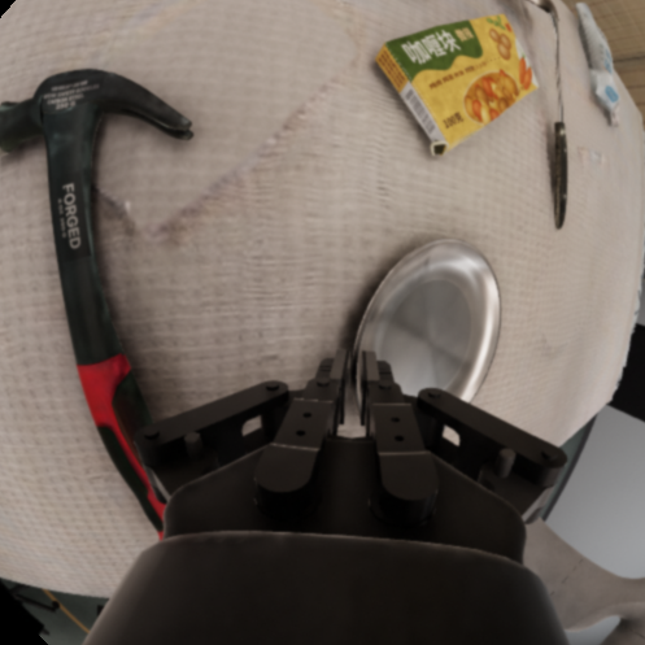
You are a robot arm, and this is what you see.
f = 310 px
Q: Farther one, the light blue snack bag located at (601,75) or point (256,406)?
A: light blue snack bag located at (601,75)
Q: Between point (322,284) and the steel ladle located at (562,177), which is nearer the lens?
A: point (322,284)
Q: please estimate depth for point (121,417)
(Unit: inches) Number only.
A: 5
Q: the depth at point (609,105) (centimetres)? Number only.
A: 22
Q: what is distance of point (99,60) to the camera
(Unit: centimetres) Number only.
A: 9
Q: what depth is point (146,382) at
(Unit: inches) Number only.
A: 6
